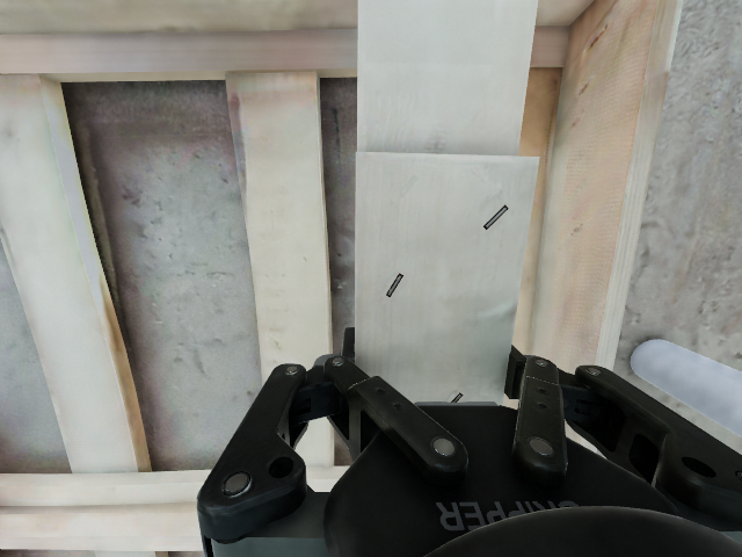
**Do you need to move left to be aligned with the white bottle at (x=717, y=383)? Answer in JSON.**
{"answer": false}

**How far ahead of the fingertips, along the gripper's axis, is the white bottle at (x=717, y=383)? In inches, please. Answer in JSON.**
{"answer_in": 2.5}

